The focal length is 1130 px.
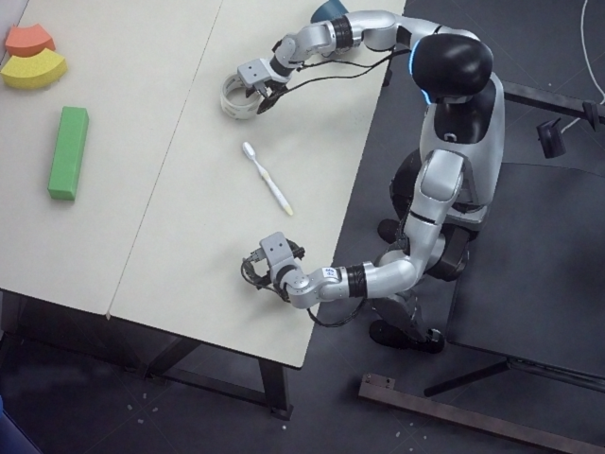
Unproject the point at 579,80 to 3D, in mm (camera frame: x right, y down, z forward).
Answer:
(832, -438, 3387)

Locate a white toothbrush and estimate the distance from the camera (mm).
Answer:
[247,148], 2369 mm

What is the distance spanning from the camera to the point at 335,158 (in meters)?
2.388

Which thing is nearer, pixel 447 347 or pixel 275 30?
pixel 275 30

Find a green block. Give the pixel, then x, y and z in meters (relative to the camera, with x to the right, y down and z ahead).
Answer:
(71, 116), at (-0.481, -0.229, 2.351)

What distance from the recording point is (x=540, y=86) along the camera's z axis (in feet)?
11.072

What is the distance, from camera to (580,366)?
8.384 ft

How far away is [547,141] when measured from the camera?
8.631 feet

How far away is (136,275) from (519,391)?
1.222 meters

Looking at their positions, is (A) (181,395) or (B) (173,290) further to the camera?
(A) (181,395)

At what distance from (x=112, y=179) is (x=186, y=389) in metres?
0.829

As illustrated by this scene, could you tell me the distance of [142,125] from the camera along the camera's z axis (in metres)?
2.404

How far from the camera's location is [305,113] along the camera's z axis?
2.427m

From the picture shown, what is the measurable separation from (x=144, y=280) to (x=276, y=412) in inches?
30.88

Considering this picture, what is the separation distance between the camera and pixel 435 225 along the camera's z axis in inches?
82.38

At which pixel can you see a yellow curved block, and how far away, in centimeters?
(48, 70), 239.1 centimeters

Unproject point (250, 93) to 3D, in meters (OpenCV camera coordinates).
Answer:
(-0.110, -0.281, 2.373)

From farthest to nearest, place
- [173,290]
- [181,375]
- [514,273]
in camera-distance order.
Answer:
1. [181,375]
2. [514,273]
3. [173,290]

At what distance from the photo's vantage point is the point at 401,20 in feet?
7.338

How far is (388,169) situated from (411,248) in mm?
1163
